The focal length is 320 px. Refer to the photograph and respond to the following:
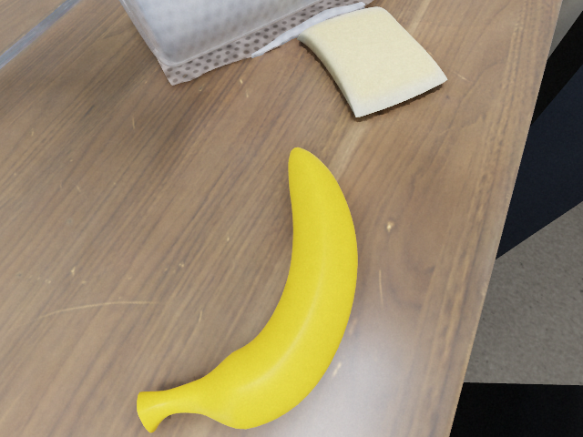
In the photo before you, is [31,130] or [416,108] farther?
[31,130]

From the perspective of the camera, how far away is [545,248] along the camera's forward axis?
1.08 metres

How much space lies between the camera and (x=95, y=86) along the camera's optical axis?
29.3 centimetres

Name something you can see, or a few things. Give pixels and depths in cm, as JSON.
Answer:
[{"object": "yellow toy banana", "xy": [323, 222], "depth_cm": 17.6}]

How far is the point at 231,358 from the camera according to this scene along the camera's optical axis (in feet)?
0.52

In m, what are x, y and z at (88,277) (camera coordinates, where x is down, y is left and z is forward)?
(0.038, 0.133, 0.211)

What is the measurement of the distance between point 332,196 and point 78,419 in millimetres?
185

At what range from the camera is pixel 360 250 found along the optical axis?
206 millimetres

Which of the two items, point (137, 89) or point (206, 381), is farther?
point (137, 89)

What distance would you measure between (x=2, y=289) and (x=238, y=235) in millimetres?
159

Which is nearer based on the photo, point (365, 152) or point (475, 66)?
point (365, 152)

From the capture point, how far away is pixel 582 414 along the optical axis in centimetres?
18.3

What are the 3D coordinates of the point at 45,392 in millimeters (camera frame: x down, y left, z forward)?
(99, 139, 182)

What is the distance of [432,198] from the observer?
218mm

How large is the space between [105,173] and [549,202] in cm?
66.7

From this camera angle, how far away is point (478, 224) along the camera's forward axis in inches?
8.18

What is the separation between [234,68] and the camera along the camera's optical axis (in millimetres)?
289

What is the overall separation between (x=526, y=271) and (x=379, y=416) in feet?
3.73
